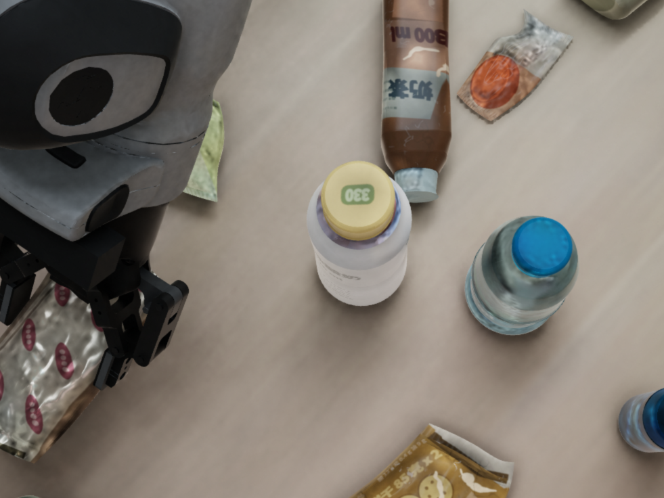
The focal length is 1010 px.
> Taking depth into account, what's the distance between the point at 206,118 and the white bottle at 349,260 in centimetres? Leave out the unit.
12.1
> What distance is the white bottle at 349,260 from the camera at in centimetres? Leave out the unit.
61.0
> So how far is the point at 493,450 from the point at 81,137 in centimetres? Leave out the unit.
40.3
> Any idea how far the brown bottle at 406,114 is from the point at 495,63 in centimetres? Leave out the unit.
10.0
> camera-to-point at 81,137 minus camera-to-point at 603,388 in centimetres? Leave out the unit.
-26.6
